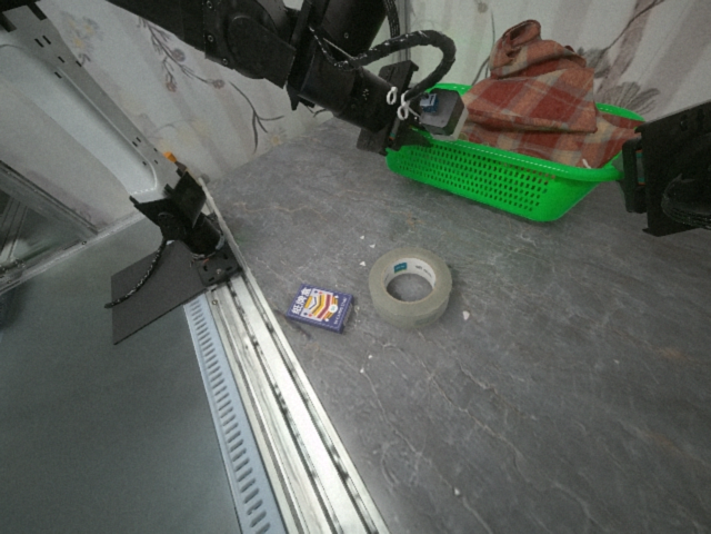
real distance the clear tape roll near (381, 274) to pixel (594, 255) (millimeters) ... 314
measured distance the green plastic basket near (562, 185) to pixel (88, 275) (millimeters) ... 881
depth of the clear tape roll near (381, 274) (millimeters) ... 368
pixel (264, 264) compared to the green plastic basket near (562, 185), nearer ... green plastic basket near (562, 185)
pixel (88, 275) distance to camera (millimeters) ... 547
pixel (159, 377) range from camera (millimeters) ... 379
